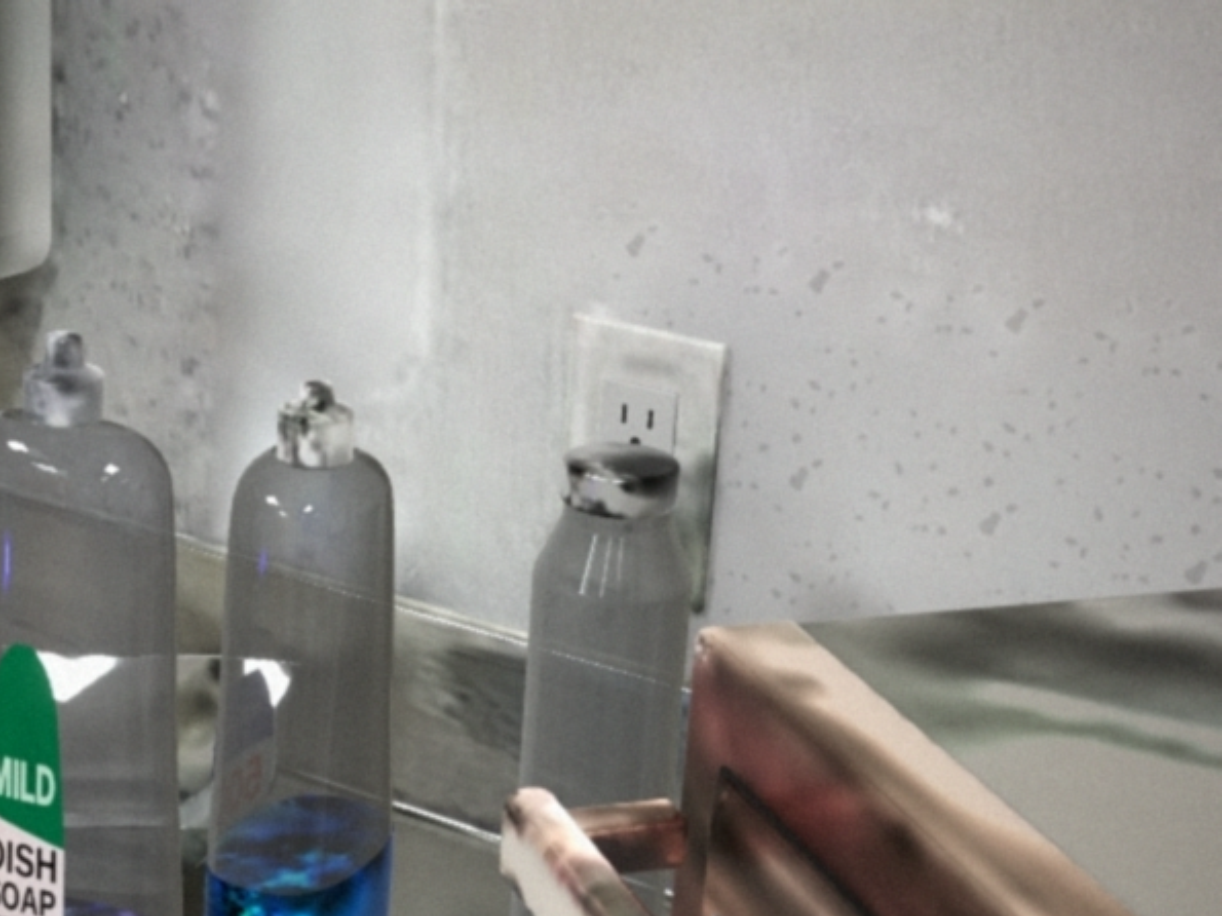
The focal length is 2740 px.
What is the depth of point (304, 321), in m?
1.192
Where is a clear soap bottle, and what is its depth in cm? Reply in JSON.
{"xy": [284, 541], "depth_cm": 98.5}
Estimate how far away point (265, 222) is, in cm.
118.8
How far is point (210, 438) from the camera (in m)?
1.239
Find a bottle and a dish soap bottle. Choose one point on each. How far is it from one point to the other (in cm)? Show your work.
Bottle: pixel (590, 629), depth ≈ 100.4 cm
Dish soap bottle: pixel (68, 567), depth ≈ 93.3 cm
Gap in the image plane ≈ 18.3 cm
Depth gap = 100.4 - 93.3 = 7.1 cm
Straight-line distance = √(gap in the image plane² + depth gap²) = √(18.3² + 7.1²) = 19.6 cm
